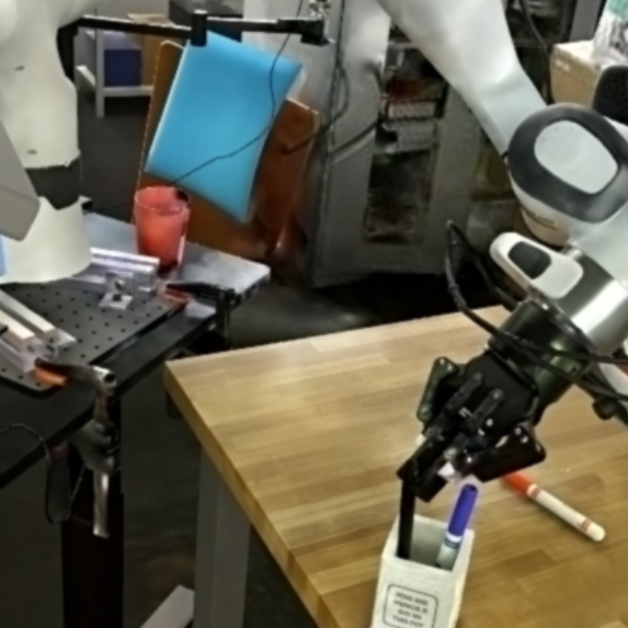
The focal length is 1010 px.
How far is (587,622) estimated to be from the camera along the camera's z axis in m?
0.922

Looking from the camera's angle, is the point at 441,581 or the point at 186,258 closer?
the point at 441,581

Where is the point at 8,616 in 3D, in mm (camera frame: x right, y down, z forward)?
(-553, 549, 1881)

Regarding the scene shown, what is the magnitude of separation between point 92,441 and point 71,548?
31.3 centimetres

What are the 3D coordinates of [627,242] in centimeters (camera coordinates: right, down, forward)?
(24.2, -5.5, 77.0)

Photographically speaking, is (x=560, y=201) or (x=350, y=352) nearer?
(x=560, y=201)

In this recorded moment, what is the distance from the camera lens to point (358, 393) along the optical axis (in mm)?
1232

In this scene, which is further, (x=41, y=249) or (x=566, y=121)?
(x=41, y=249)

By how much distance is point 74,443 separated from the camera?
1191 millimetres

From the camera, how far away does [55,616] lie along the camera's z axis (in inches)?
74.39

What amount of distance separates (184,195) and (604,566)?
794 mm

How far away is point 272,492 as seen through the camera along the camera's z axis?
1.050 m

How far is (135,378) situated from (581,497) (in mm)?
539

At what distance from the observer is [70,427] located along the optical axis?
3.721 ft

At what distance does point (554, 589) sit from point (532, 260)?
0.355 m

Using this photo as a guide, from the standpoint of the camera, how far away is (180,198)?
1479 millimetres

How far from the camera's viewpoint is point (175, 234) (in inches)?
56.59
